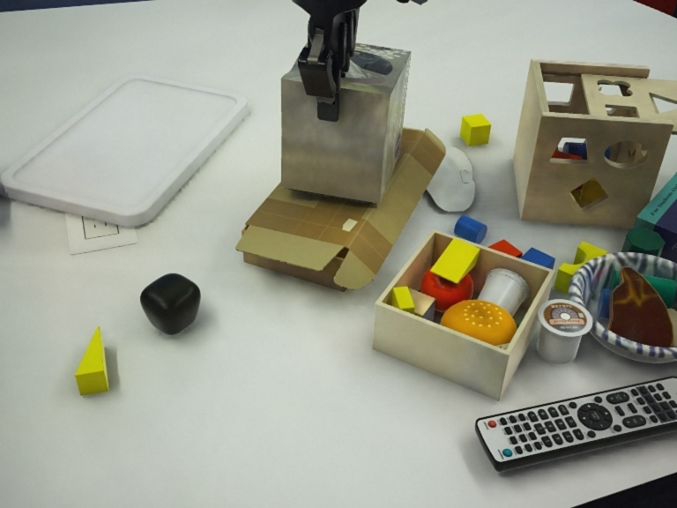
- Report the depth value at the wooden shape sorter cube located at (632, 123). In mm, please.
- approx. 868 millimeters
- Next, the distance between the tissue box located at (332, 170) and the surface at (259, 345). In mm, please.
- approx. 202 millimeters
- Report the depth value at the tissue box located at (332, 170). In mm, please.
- approx. 864 millimeters
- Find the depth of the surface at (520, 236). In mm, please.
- approx. 941 millimeters
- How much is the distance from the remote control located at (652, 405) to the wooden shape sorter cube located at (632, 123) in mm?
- approx. 312 millimeters
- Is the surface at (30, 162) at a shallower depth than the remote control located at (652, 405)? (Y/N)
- N
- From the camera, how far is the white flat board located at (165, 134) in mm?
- approx. 1074 millimeters
